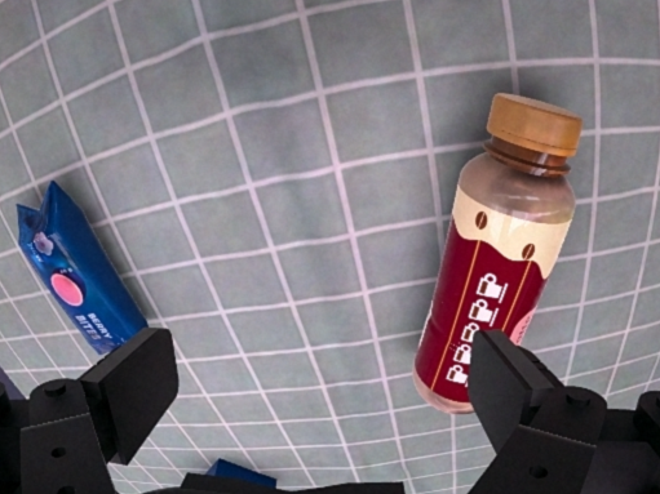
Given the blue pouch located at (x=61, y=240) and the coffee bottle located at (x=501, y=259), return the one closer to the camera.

the coffee bottle

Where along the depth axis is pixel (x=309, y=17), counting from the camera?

around 0.166 m

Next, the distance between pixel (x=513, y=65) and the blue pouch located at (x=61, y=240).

around 0.247 m

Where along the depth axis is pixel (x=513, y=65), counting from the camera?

around 0.169 m

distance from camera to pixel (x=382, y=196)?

around 0.208 m

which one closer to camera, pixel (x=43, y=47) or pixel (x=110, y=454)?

pixel (x=110, y=454)

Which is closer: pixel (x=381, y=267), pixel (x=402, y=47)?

pixel (x=402, y=47)

